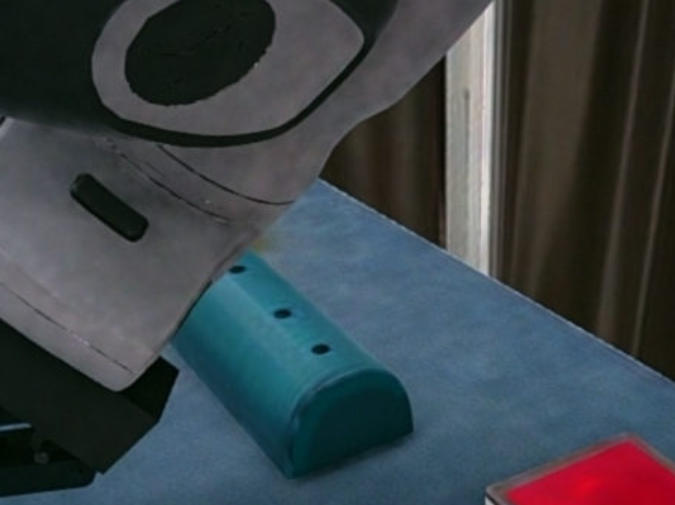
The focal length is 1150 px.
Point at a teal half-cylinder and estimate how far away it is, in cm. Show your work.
Pixel: (272, 341)
Endpoints: (240, 425), (344, 329)
Apparent size = √((344 - 240)² + (425 - 329)²) = 142 px
Real size ≈ 6.2 cm
Depth = focal length · real size / apparent size = 1150 · 6.2 / 142 = 50.2 cm
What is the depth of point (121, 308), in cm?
28.5
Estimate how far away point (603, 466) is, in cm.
46.0
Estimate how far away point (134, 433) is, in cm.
30.7
